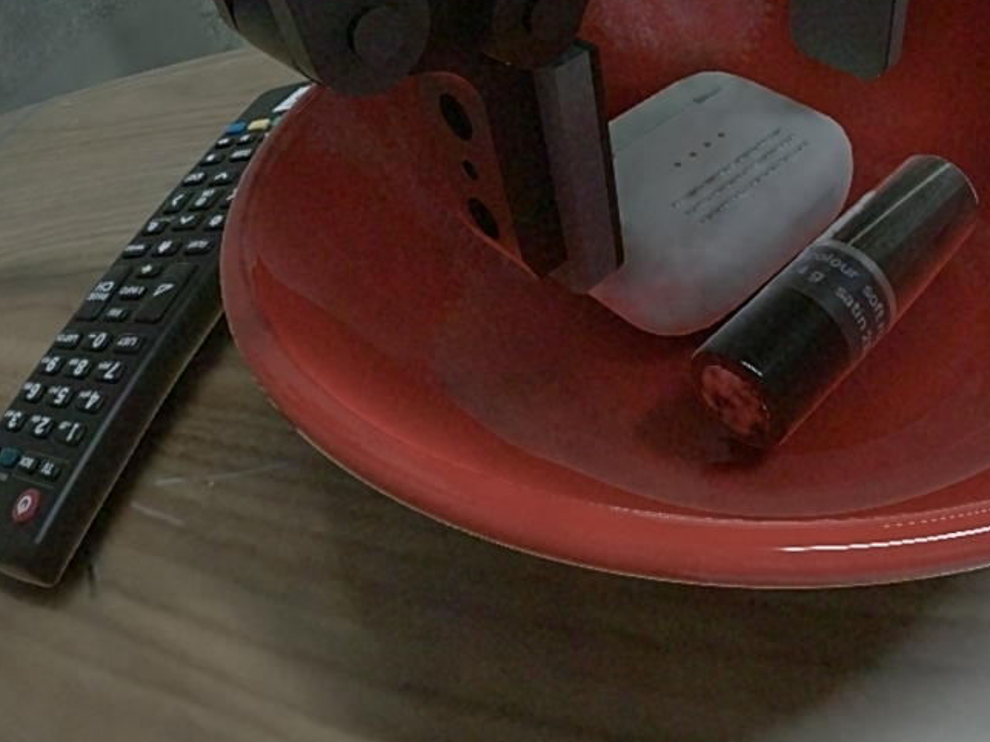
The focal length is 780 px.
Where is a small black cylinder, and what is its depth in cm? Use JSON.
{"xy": [830, 289], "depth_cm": 10.8}
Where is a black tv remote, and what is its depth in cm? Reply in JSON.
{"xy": [62, 415], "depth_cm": 14.3}
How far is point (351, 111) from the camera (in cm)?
13.5
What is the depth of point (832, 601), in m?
0.10
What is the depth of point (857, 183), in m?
0.16
